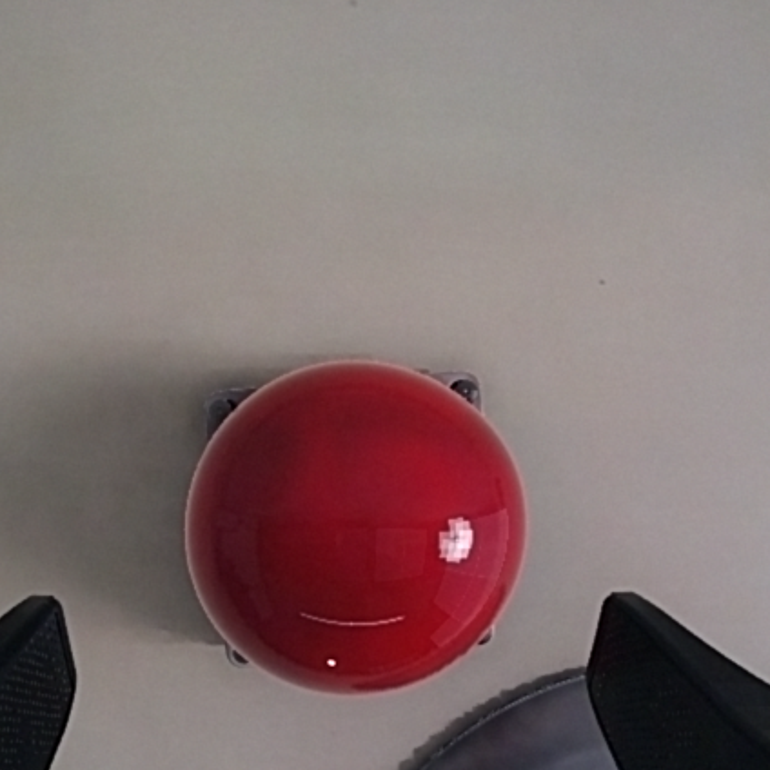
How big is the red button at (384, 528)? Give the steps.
Physical size ≈ 8.4 cm
Endpoints: (185, 528), (526, 528)
Apparent size = 526 - 185 = 341 px
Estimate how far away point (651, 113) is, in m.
0.222
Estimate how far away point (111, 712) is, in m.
0.238
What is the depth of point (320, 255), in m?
0.228
